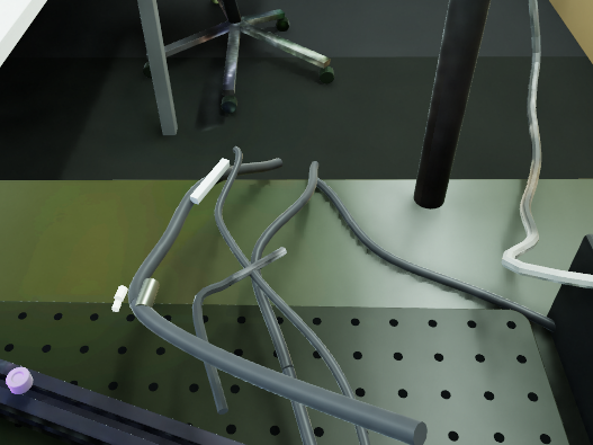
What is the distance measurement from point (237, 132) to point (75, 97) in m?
0.648

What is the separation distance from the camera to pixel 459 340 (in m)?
0.396

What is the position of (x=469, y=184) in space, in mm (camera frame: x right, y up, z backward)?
(148, 33, -521)

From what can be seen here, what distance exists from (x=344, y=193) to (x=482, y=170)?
4.699ft

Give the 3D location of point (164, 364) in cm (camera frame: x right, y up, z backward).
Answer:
(-8.4, -9.0, -38.3)

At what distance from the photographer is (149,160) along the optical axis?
1.878m

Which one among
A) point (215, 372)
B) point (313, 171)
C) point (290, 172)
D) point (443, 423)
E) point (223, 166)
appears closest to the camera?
point (215, 372)

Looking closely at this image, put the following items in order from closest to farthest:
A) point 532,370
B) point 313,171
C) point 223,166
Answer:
point 532,370
point 223,166
point 313,171

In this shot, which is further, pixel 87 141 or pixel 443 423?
pixel 87 141

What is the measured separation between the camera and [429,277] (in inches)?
17.45

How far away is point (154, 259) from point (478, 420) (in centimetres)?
21.0

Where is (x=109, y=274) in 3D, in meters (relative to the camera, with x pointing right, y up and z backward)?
(-0.142, -0.039, -0.451)

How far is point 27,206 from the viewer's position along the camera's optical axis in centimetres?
50.3

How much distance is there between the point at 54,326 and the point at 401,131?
1698mm

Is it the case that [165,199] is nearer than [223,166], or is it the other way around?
[223,166]

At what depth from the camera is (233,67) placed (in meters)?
2.092

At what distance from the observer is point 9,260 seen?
461 mm

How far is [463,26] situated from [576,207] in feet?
0.660

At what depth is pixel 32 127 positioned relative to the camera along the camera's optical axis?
2.002m

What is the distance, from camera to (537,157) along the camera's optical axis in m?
0.504

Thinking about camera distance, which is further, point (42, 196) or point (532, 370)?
point (42, 196)

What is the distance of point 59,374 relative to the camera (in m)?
0.377

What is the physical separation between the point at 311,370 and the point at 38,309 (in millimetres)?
194
